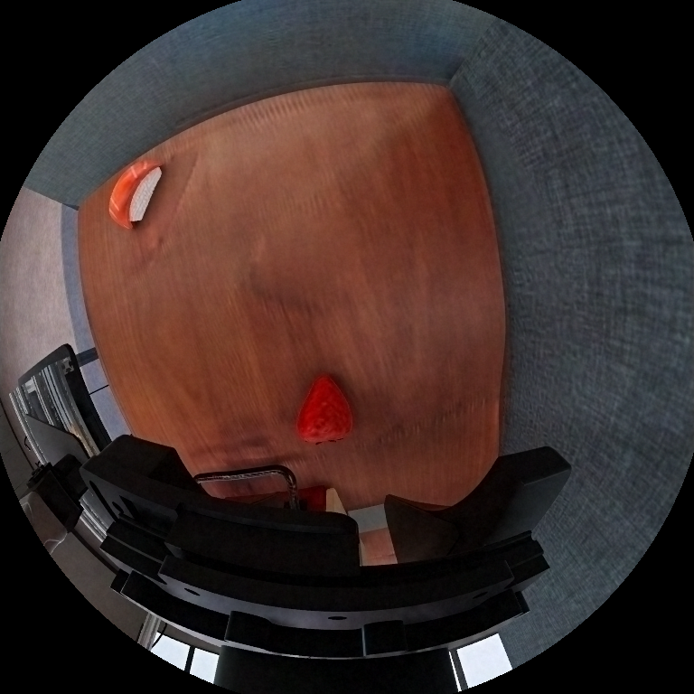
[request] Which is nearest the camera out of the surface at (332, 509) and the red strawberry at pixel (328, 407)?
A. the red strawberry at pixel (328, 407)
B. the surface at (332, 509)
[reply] A. the red strawberry at pixel (328, 407)
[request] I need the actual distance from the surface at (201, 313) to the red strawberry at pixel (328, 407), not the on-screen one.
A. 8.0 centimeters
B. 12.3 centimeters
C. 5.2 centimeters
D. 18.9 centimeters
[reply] B. 12.3 centimeters
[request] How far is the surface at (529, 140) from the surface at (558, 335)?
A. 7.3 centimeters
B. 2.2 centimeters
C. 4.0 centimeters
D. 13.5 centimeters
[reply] D. 13.5 centimeters
